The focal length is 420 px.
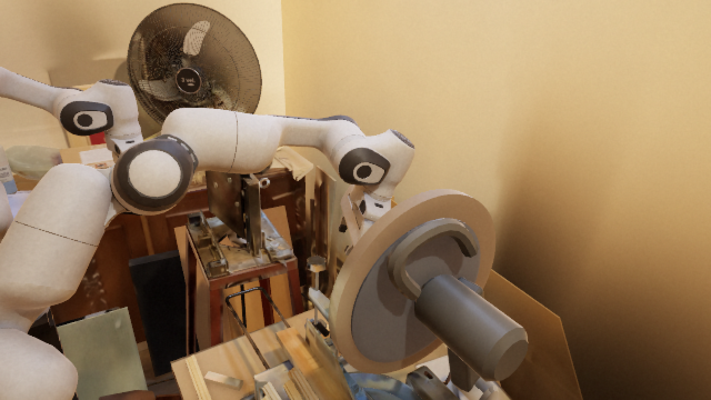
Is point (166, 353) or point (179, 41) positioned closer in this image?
point (179, 41)

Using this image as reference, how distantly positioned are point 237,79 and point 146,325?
117.5cm

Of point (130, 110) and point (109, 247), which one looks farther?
point (109, 247)

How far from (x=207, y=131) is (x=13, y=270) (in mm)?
321

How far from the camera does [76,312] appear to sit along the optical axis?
6.049 ft

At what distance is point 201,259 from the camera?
47.12 inches

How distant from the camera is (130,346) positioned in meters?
1.66

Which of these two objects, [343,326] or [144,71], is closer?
[343,326]

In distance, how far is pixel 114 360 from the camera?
1.65 meters

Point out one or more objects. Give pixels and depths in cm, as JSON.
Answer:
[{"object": "pale wood molding", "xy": [196, 377], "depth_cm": 99.4}, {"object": "small pale offcut", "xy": [228, 382], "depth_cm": 98.1}, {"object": "dark grey round machine", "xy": [393, 293], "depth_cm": 64.0}]

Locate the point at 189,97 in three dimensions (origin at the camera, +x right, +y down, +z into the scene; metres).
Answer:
(-0.714, -0.442, 1.816)

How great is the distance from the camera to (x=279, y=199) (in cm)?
219.3

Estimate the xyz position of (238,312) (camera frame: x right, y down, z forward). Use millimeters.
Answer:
(-584, 562, 2104)

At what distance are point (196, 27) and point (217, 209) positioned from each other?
92.2 centimetres

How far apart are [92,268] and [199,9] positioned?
3.883ft

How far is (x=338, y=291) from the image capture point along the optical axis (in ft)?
1.97

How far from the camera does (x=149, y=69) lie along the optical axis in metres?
1.78

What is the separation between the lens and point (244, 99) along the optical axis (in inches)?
74.68
